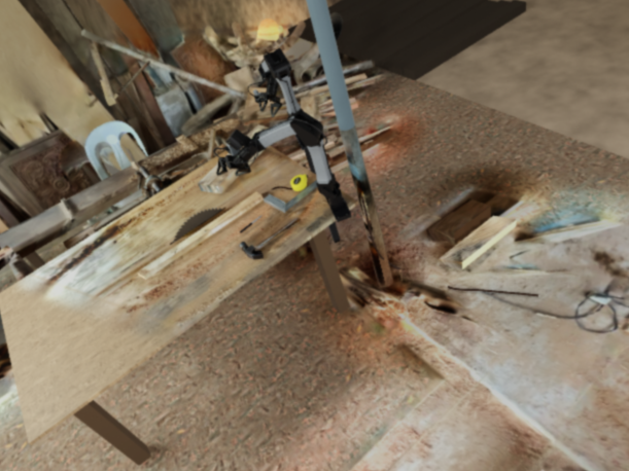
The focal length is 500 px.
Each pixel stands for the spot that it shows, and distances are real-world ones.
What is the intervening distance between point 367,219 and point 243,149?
29.70 inches

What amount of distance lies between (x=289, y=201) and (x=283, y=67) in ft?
2.155

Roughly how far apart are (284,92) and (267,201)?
0.573 m

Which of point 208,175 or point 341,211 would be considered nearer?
point 341,211

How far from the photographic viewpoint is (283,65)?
7.861 ft

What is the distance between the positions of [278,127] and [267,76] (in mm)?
837

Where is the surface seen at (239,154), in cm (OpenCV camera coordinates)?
(-31.7, -34.1, 210.2)

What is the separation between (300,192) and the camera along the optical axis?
233.4 centimetres

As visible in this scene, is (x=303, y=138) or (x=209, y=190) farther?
(x=209, y=190)

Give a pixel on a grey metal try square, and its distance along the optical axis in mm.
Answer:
(278, 202), 2309 mm

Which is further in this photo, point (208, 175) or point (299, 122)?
point (208, 175)

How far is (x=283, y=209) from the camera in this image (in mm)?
2256

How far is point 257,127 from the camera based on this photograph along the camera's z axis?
277.4cm

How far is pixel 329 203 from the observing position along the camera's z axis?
2170 mm

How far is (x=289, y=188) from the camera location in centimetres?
237.6

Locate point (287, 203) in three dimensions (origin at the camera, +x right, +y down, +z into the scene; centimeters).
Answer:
(-12.4, -15.0, 229.8)

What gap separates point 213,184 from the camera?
2.485 m

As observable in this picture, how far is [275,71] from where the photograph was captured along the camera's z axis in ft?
7.839
